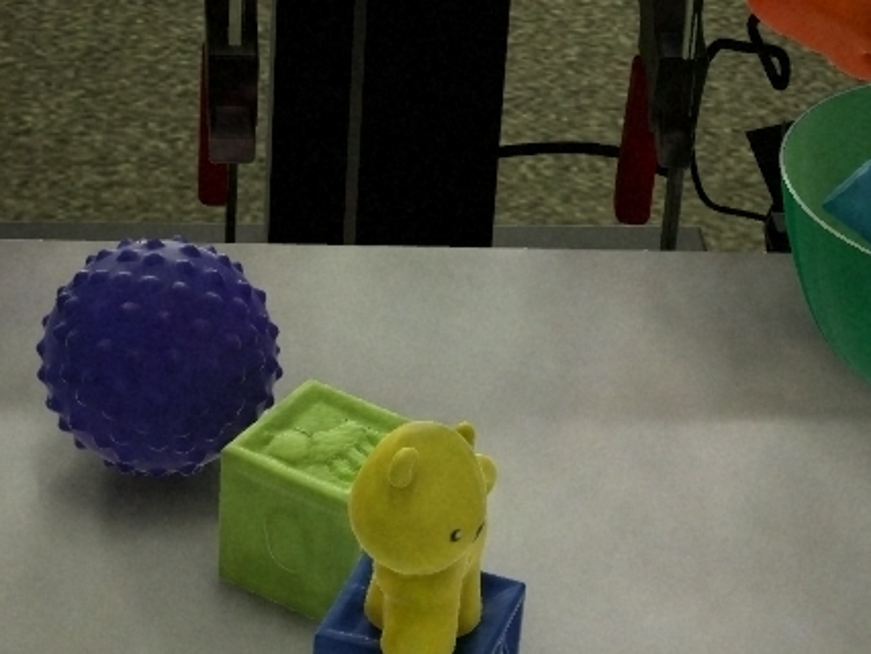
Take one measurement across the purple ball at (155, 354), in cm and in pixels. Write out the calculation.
True size ≈ 8.2 cm
Endpoints: (70, 433), (243, 273)
Size in the image = √((243 - 70)² + (433 - 273)²) = 236 px
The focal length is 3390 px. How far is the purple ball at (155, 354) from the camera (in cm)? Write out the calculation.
Depth = focal length × true size / size in the image = 3390 × 8.2 / 236 = 117.8 cm
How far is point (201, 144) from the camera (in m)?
1.42
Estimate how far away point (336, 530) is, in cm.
112.6
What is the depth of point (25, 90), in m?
2.69
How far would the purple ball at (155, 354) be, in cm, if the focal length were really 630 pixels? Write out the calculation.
Depth = focal length × true size / size in the image = 630 × 8.2 / 236 = 21.9 cm
